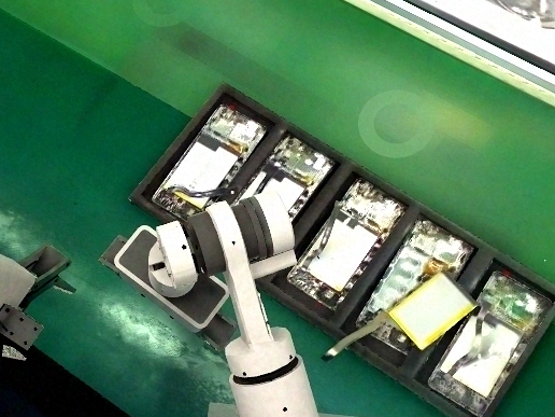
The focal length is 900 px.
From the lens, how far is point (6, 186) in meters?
1.172

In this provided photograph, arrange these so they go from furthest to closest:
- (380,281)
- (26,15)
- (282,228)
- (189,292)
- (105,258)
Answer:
1. (26,15)
2. (380,281)
3. (105,258)
4. (189,292)
5. (282,228)

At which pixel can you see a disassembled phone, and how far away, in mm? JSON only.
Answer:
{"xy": [409, 267], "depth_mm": 1057}

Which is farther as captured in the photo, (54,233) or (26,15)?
(26,15)

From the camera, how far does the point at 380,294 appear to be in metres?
1.049

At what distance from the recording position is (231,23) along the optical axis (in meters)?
1.239

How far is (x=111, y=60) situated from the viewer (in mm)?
1237

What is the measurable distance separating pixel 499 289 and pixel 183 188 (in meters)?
0.401

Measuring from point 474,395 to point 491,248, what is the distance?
0.564 ft

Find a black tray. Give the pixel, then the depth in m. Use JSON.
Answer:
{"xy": [414, 375], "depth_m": 1.001}

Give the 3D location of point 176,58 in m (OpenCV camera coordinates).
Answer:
(-0.137, -0.204, 1.227)

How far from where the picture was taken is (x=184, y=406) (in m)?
1.040

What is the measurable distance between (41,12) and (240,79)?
0.315 m

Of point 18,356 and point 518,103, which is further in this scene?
point 518,103

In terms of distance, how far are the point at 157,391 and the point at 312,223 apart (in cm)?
26.9

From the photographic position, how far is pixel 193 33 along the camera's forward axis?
1.239 metres

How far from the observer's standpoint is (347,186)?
3.639 feet

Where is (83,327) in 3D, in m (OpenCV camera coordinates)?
(-0.235, 0.143, 1.089)

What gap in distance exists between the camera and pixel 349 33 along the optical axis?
3.974 ft
